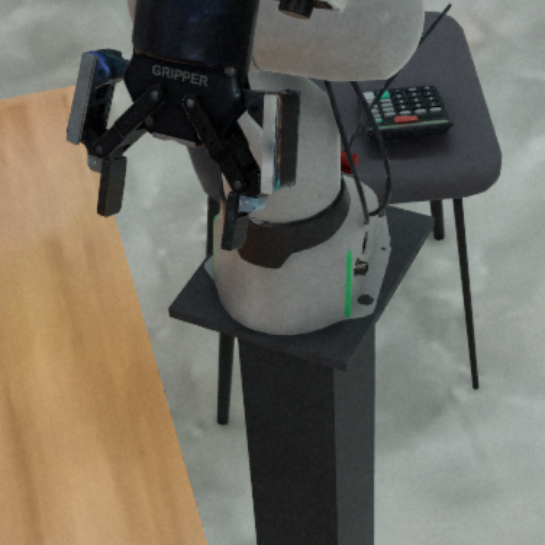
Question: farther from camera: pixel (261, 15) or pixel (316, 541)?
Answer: Pixel (316, 541).

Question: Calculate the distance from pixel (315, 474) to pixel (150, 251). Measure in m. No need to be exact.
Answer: 1.1 metres.

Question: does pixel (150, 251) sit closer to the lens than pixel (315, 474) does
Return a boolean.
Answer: False

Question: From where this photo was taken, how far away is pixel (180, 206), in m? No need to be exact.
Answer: 2.7 metres.

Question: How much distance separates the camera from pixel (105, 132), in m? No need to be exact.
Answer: 0.9 metres.

